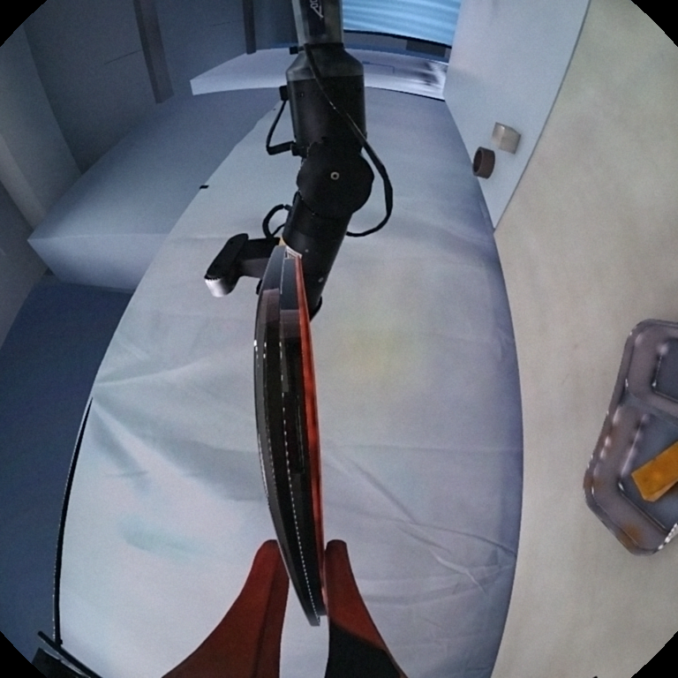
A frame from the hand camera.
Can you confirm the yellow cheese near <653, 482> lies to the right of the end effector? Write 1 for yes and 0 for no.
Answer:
1
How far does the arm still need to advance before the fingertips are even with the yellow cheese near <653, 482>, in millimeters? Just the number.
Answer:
47
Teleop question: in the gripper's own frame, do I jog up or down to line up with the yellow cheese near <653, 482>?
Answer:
down
